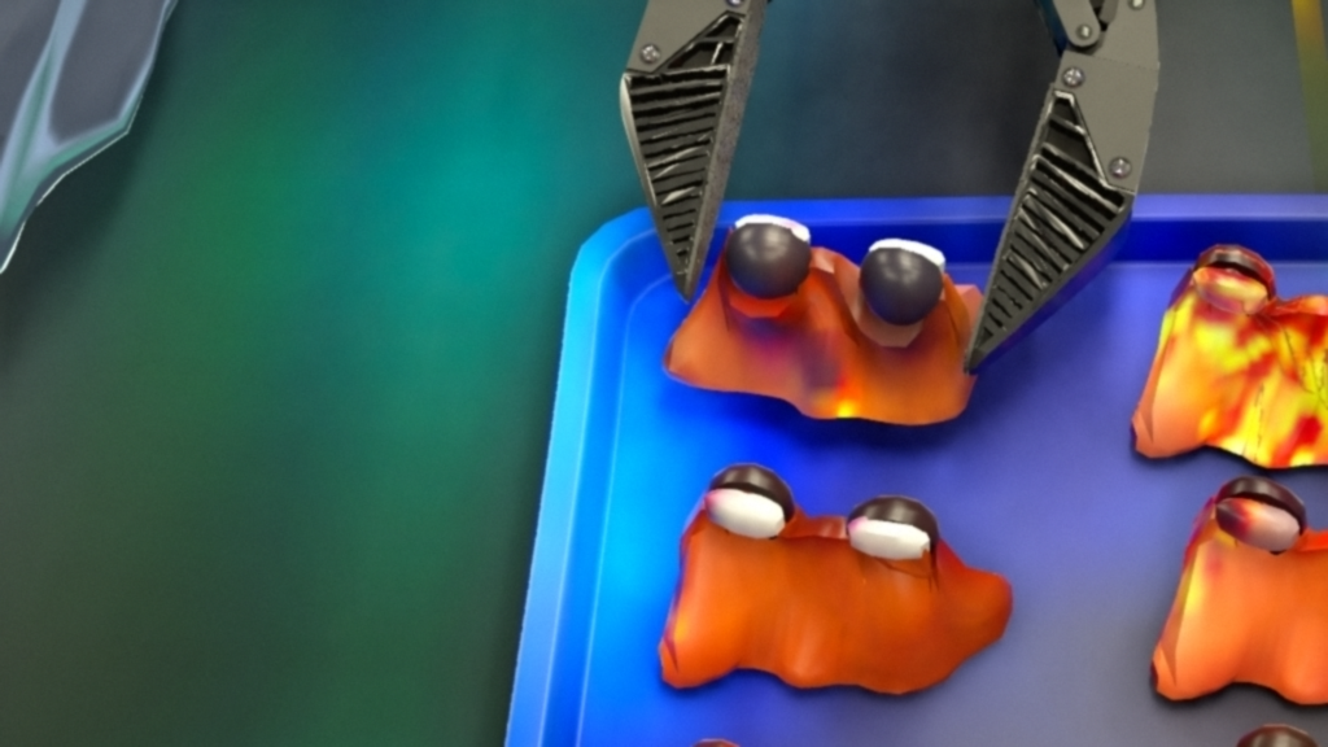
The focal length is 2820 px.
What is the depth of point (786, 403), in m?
0.698
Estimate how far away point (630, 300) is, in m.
0.726
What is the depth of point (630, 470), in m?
0.688
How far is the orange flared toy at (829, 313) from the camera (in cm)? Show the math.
Physical span ~ 4.0 cm
Endpoints: (811, 417), (840, 254)
Span in the image = sqrt((840 - 811)**2 + (417 - 254)**2) = 166 px
Depth = focal length * physical span / span in the image = 2820 * 4.0 / 166 = 68.0 cm
